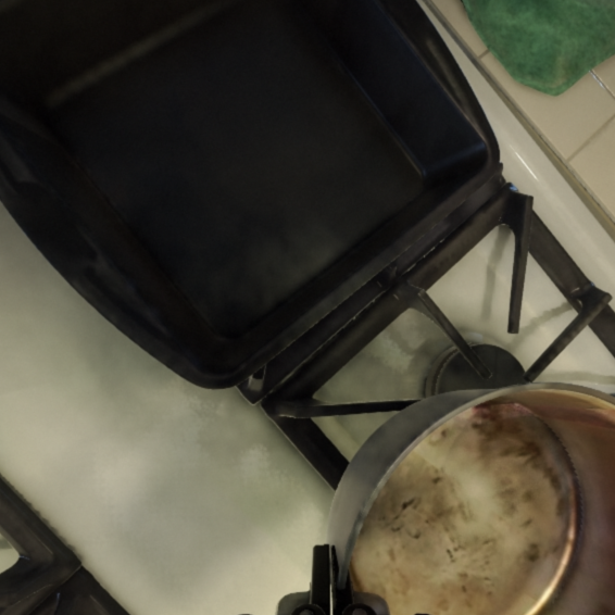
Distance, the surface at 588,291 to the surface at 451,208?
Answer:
Approx. 17.3 cm
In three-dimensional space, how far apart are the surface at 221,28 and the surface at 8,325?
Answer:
Approx. 23.5 cm
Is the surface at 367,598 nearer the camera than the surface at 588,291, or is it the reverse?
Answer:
The surface at 367,598
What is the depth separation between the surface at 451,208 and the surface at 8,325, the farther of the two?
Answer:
Approx. 3.7 cm
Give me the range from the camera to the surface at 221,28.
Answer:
Approx. 23.6 cm
